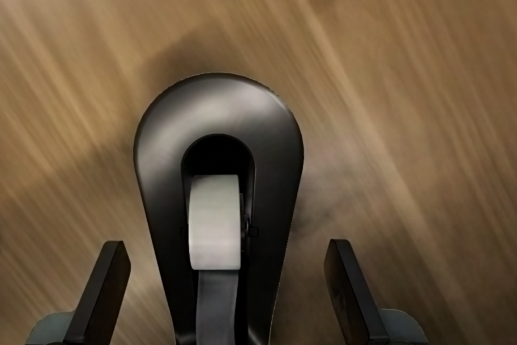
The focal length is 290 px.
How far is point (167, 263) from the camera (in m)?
0.123
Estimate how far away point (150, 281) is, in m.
0.184
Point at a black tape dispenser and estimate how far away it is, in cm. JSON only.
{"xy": [209, 240], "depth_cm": 10.8}
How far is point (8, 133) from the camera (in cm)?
16.8
